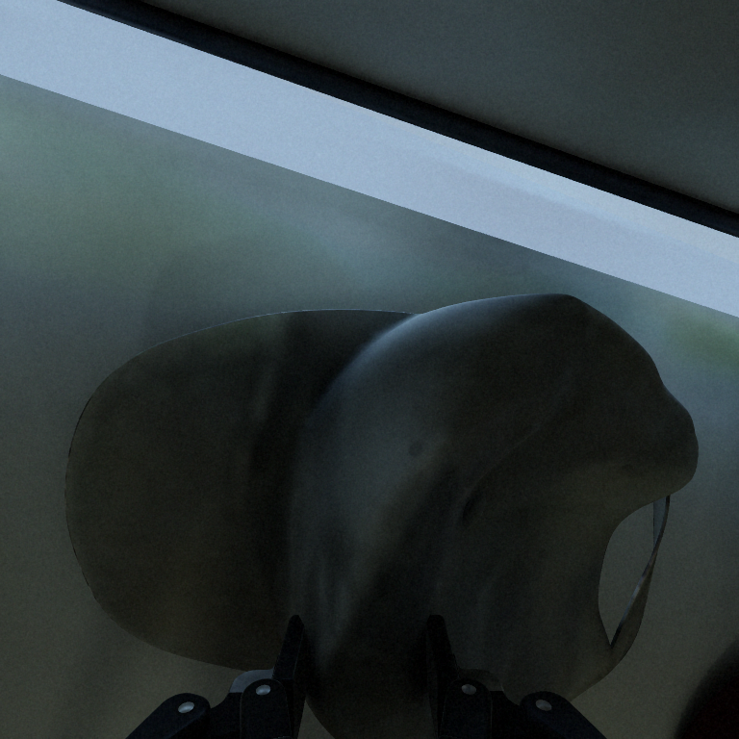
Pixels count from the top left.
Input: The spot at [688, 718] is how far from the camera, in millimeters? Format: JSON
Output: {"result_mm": 301}
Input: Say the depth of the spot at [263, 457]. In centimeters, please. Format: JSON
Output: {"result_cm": 19.2}
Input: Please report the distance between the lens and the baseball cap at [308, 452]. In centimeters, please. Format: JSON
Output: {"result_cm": 18.4}
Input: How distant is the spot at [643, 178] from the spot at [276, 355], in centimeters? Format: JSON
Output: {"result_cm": 20.6}
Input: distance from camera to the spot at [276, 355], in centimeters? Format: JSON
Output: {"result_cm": 20.0}
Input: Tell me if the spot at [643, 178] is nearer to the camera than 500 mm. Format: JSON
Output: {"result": true}
